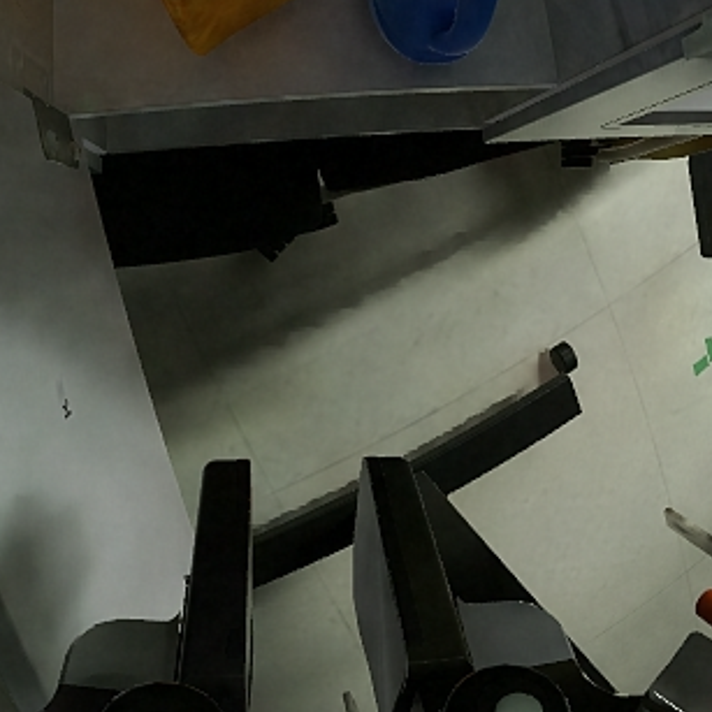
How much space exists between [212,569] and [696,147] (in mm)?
846

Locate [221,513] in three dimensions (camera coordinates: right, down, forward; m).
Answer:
(-0.016, 0.020, 0.078)

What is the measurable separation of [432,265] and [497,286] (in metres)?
0.110

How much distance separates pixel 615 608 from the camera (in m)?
1.128

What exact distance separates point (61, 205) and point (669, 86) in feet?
0.850

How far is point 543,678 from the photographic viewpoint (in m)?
0.056

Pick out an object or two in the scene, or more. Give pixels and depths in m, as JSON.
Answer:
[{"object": "cabinet door", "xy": [17, 427], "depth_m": 0.136}]

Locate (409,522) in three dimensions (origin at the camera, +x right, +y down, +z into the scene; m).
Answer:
(0.007, 0.021, 0.080)

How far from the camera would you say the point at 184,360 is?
2.895 feet

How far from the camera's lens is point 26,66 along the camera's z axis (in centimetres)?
20.3

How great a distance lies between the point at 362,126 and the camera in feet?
1.233

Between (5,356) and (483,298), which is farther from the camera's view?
(483,298)

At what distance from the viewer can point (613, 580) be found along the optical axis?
43.78 inches

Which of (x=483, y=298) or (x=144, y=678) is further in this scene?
(x=483, y=298)

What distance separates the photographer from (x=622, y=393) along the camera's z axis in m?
1.040

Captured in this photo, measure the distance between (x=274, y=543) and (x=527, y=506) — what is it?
16.70 inches

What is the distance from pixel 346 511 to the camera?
0.886 m

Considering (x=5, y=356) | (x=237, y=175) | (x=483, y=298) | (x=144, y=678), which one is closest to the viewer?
(x=144, y=678)
